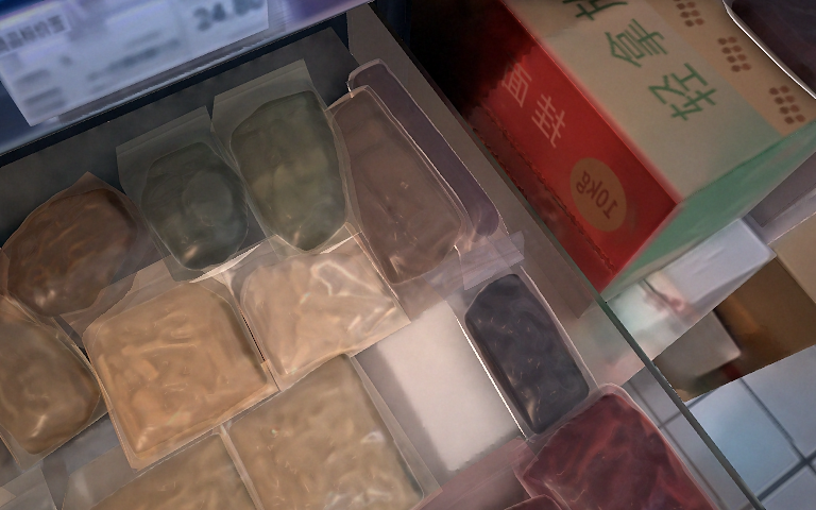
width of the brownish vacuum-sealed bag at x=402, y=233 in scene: 3.2 inches
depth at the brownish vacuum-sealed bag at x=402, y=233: 19.1 inches
